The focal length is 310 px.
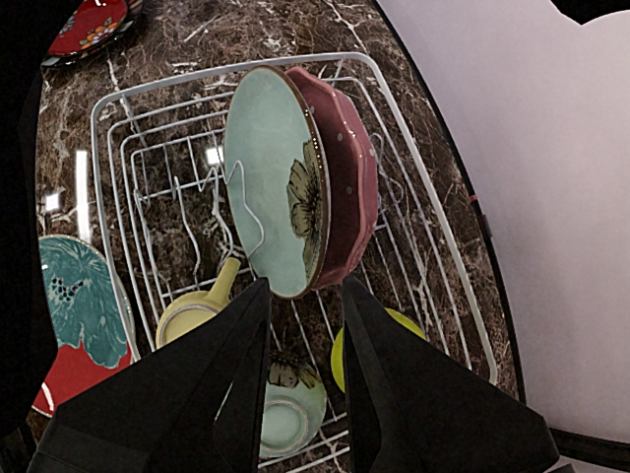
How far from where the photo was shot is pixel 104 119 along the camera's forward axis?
34.1 cm

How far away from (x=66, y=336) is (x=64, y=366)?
36 mm

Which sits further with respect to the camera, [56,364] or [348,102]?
[56,364]

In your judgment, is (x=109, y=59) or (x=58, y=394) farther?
(x=109, y=59)

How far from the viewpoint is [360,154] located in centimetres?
18.7

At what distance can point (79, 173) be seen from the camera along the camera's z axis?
12.51 inches

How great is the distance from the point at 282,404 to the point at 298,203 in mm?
173

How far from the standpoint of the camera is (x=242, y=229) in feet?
1.110

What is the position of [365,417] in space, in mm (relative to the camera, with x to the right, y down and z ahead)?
(14, 48, 74)

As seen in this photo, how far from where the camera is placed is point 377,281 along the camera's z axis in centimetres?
38.3

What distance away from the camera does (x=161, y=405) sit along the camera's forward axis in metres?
0.034

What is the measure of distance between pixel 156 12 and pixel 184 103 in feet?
1.015

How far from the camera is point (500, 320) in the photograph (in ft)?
1.376

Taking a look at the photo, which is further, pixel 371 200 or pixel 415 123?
pixel 415 123

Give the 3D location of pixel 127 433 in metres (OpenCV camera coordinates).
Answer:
(-0.022, 0.024, 0.028)

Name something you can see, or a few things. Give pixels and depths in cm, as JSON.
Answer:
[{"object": "white wire dish rack", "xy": [379, 75], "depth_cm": 31.6}]

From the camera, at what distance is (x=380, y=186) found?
1.362 feet

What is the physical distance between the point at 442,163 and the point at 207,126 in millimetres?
351
